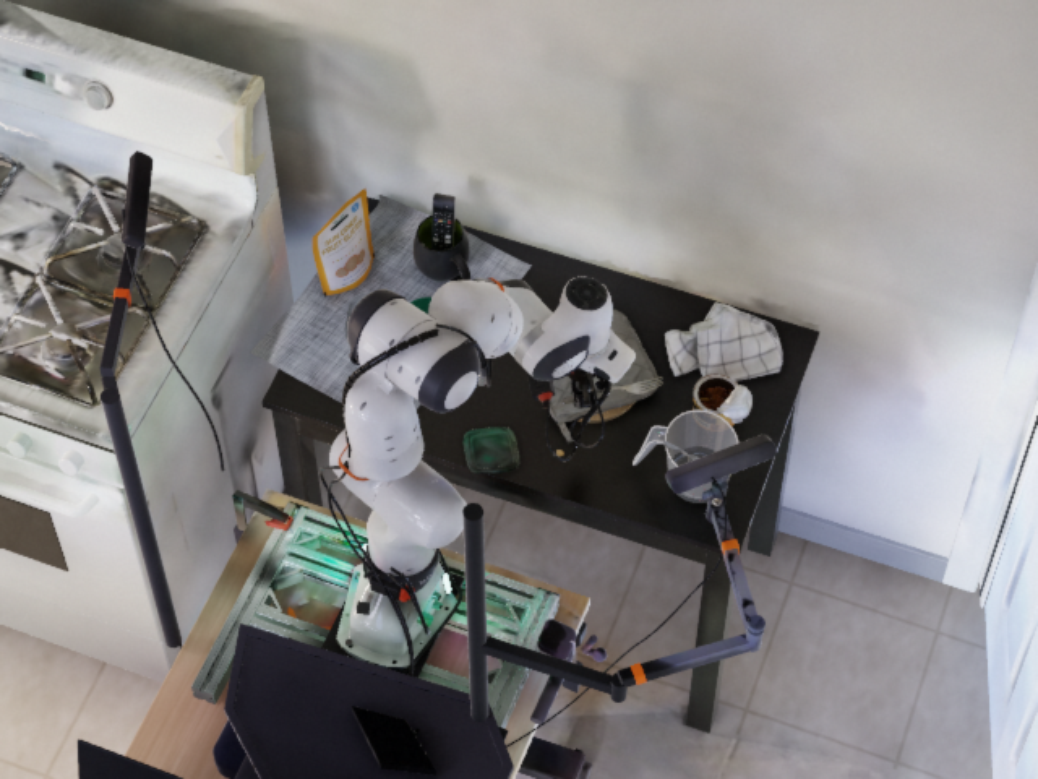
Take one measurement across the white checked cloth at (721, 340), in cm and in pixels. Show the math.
Actual size: about 21.2 cm
Opposite edges: (665, 336), (781, 346)
Size in pixels = sqrt((781 - 665)^2 + (346 - 336)^2) = 116 px
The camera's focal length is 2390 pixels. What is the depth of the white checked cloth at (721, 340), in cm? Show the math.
Distance from the camera = focal length * actual size / size in pixels = 2390 * 21.2 / 116 = 436.8 cm
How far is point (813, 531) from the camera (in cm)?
495.6
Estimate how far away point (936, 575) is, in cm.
492.0
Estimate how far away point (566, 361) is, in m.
3.83
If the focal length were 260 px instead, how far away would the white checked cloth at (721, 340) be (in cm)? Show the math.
Distance from the camera = focal length * actual size / size in pixels = 260 * 21.2 / 116 = 47.5 cm
